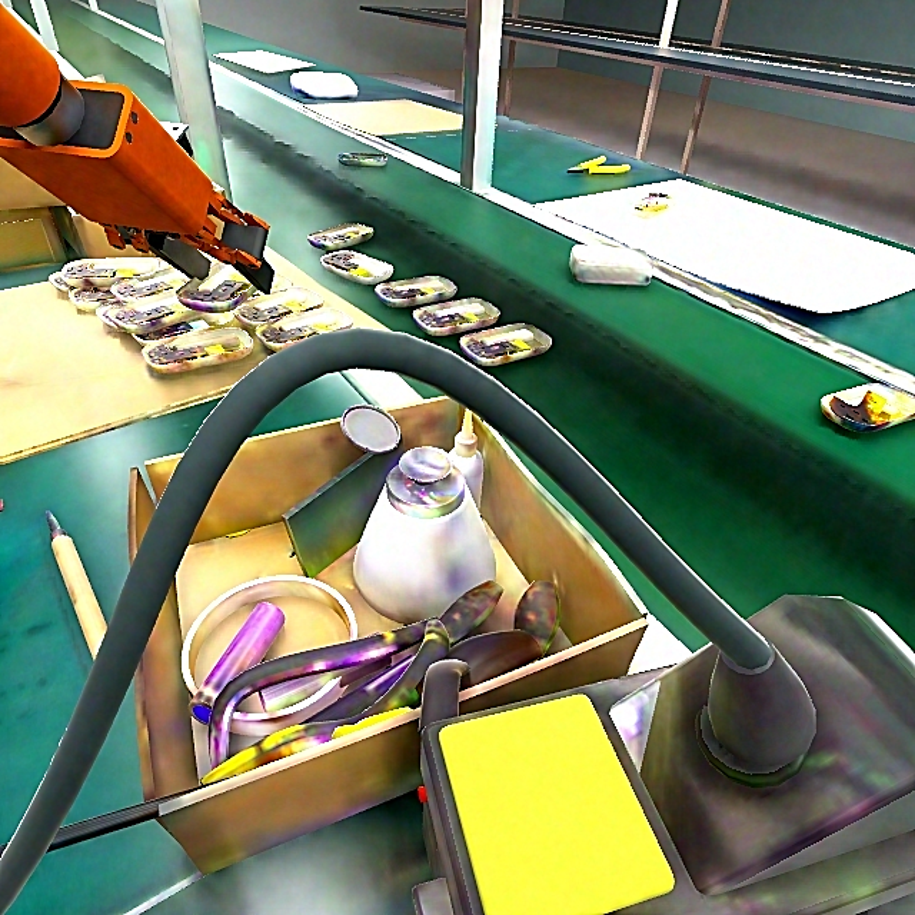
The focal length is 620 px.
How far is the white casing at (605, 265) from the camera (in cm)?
72.3
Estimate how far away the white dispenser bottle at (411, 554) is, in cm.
34.6
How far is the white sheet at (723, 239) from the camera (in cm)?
88.9
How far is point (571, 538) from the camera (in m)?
0.307
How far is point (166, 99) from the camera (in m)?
1.526
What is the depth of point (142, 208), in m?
0.361
